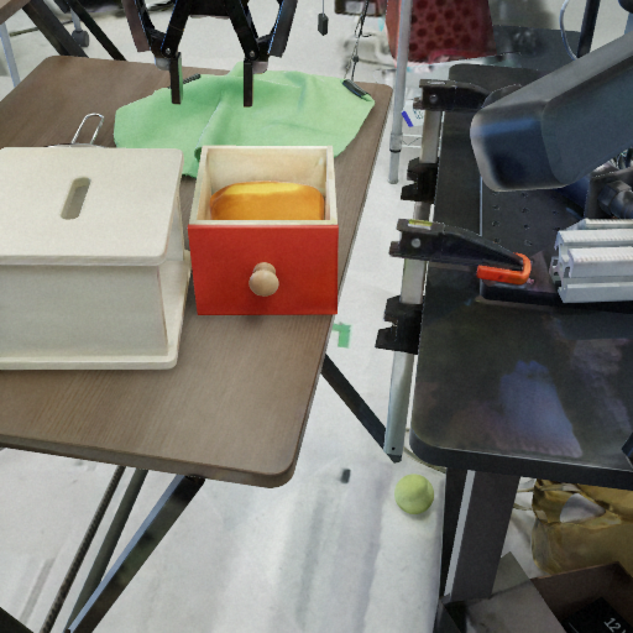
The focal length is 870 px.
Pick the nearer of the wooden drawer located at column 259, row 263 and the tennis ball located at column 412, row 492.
wooden drawer
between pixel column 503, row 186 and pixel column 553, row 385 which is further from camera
pixel column 553, row 385
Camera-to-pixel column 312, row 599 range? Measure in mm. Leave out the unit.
1306
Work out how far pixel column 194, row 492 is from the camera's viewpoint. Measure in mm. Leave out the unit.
625
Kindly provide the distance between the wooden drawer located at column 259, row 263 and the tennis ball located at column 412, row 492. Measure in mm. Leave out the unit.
800
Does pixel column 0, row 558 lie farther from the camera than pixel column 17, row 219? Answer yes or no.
yes
